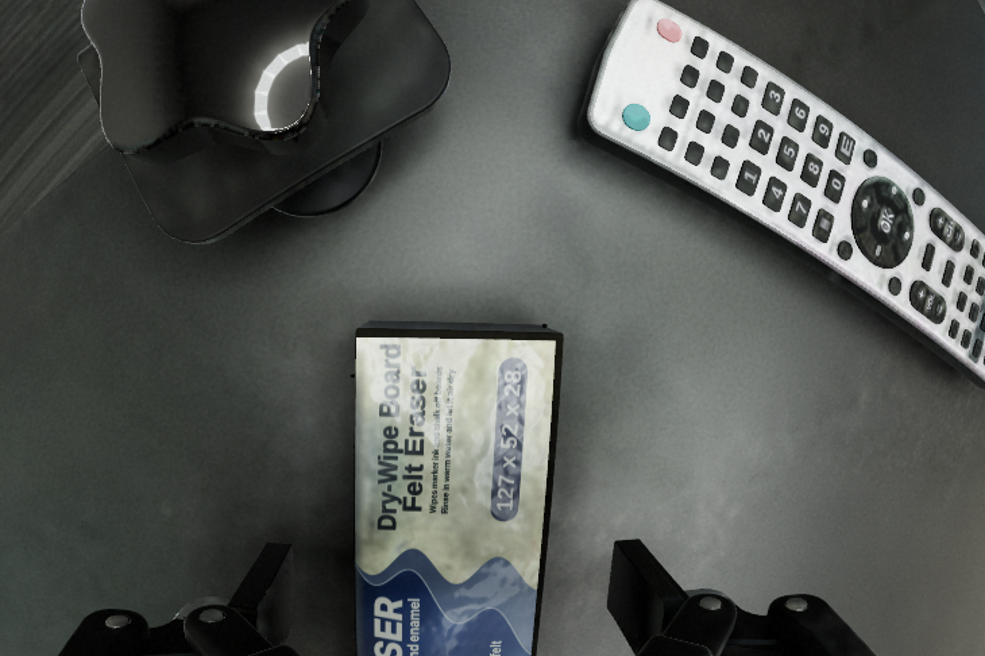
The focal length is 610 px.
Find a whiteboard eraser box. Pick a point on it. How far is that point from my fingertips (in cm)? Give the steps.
Where the fingertips would meet: at (452, 560), depth ≈ 16.4 cm
Whiteboard eraser box: at (485, 451), depth ≈ 14.8 cm
Forward = object depth - fingertip depth = 14.8 - 16.4 = -1.6 cm
Right of the fingertips ≈ 0.7 cm
Down from the fingertips ≈ -3.5 cm
Total distance = √(forward² + right² + down²) = √((-1.6)² + 0.7² + (-3.5)²) = 3.9 cm
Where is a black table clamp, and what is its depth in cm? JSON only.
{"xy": [308, 62], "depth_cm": 8.0}
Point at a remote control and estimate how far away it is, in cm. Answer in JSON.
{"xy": [791, 157], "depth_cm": 14.7}
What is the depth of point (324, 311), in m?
0.17
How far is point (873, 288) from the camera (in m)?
0.15
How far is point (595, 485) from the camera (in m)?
0.18
